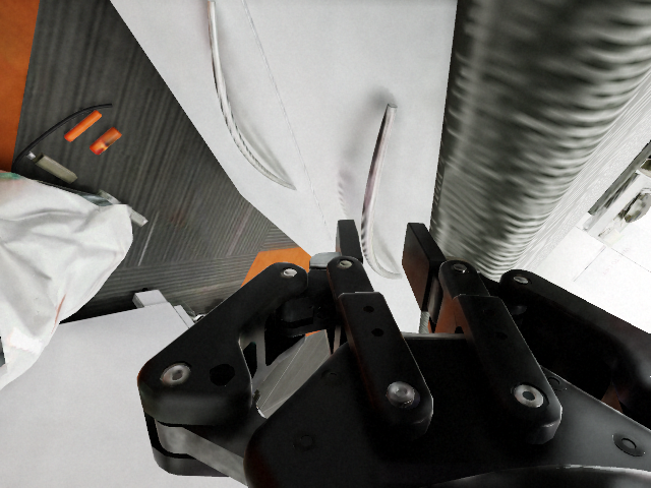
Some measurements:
**Question:** Is the surface at <350, 464> out past 5 centimetres from the camera? Answer yes or no.
**Answer:** Yes.

**Question:** Need depth of the surface at <340, 74> from the camera. [cm]
**Answer:** It's roughly 19.9 centimetres from the lens.

**Question:** I'd like the distance from the camera to the surface at <465, 137>. [cm]
**Answer:** It's about 15.8 centimetres away.

**Question:** Could you check which is nearer to the camera, the surface at <390, 316> or the surface at <361, 33>?
**Answer:** The surface at <390, 316>, I think.

